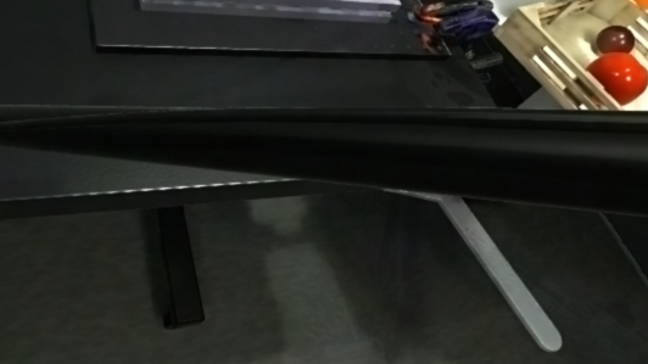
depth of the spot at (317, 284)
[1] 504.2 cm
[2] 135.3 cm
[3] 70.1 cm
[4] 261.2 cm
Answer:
2
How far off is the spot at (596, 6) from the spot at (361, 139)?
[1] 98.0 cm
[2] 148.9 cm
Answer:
1
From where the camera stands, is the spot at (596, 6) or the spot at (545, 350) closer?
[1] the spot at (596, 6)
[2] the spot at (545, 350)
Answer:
1
